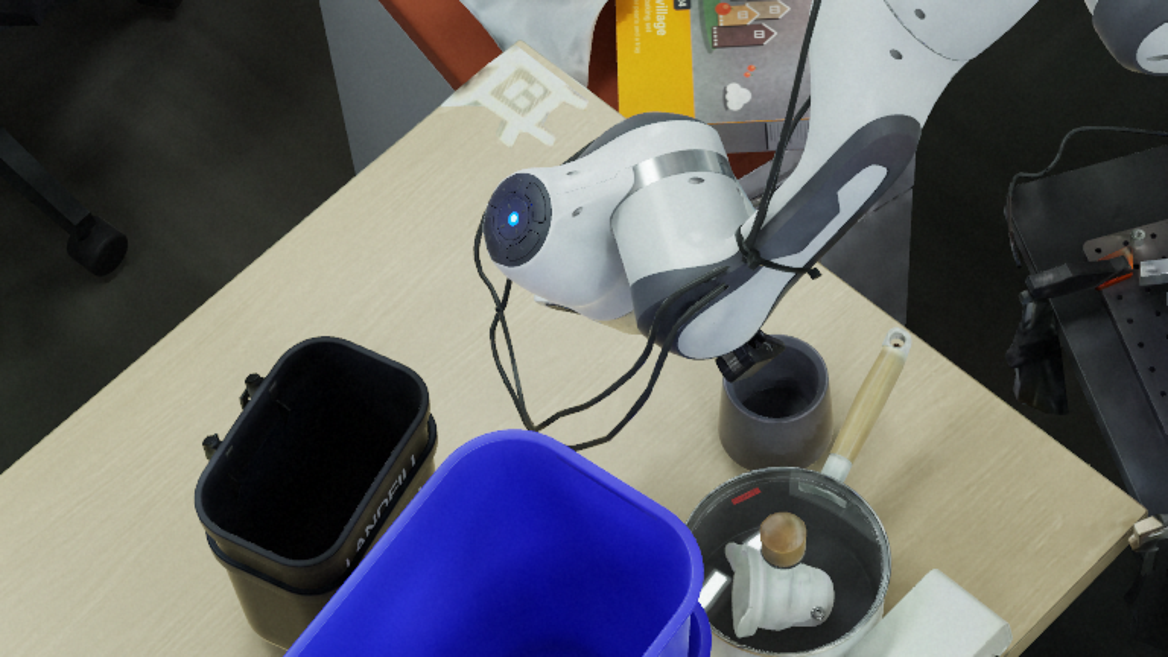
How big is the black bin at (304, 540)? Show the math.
True size ≈ 19.5 cm
Opposite edges: (238, 560), (374, 351)
Apparent size = √((374 - 238)² + (560 - 351)²) = 249 px
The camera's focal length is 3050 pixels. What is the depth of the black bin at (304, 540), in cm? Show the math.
Depth = focal length × true size / apparent size = 3050 × 19.5 / 249 = 238.9 cm
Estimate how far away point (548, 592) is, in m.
2.239
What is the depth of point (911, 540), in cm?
250.1
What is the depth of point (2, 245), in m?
3.627
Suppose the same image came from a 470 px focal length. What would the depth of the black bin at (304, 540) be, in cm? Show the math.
Depth = focal length × true size / apparent size = 470 × 19.5 / 249 = 36.8 cm
